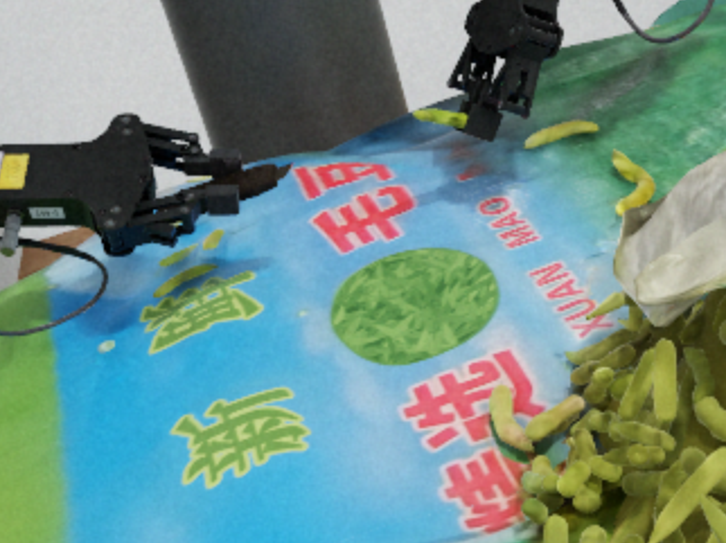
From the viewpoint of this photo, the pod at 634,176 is 805 millimeters away.
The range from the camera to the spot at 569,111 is 907 millimeters.
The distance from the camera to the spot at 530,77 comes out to 757 millimeters.
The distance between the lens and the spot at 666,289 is 546 millimeters.
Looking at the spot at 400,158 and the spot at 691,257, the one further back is the spot at 400,158.
